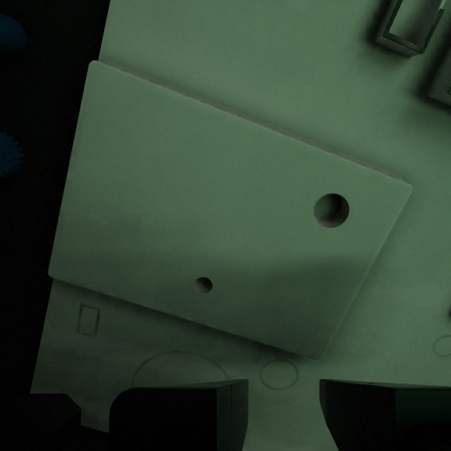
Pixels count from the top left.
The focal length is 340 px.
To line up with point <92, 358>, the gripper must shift left.
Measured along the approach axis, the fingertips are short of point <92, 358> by 4.4cm.
